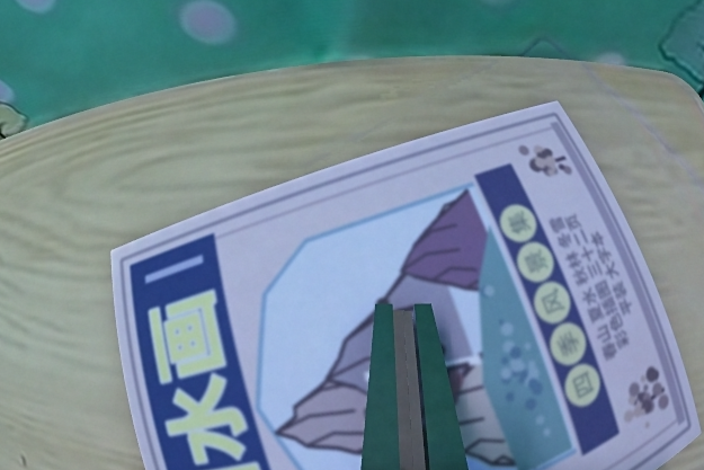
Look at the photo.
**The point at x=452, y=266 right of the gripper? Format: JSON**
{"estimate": true}

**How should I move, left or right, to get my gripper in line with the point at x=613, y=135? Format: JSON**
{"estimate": "right"}

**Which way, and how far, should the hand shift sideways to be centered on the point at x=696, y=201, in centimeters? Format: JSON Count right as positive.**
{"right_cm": 15.1}

